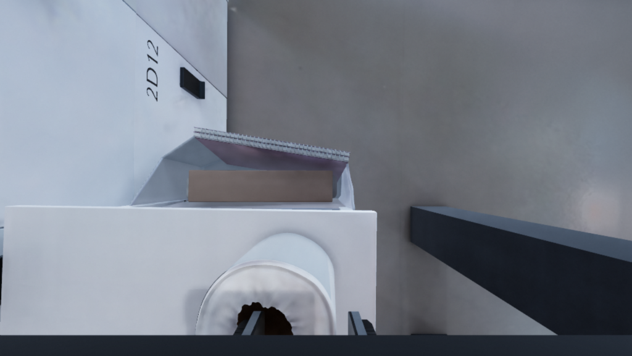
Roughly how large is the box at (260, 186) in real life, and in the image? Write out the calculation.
Actual size ≈ 27.2 cm
Edges: (188, 186), (332, 186)
Apparent size = 332 - 188 = 144 px
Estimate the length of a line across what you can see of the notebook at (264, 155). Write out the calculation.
Actual size ≈ 29.4 cm
Edges: (205, 146), (344, 169)
Apparent size = √((344 - 205)² + (169 - 146)²) = 141 px
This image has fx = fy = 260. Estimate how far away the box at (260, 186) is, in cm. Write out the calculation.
Distance from the camera = focal length · actual size / apparent size = 260 · 27.2 / 144 = 49.1 cm
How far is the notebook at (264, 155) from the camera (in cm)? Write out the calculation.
Distance from the camera = focal length · actual size / apparent size = 260 · 29.4 / 141 = 54.2 cm
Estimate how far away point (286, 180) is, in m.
0.49
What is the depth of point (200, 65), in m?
0.79
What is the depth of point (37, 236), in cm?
27.9
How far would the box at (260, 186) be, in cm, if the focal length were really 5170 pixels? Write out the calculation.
Distance from the camera = focal length · actual size / apparent size = 5170 · 27.2 / 144 = 976.6 cm
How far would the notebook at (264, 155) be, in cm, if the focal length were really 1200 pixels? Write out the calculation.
Distance from the camera = focal length · actual size / apparent size = 1200 · 29.4 / 141 = 250.2 cm
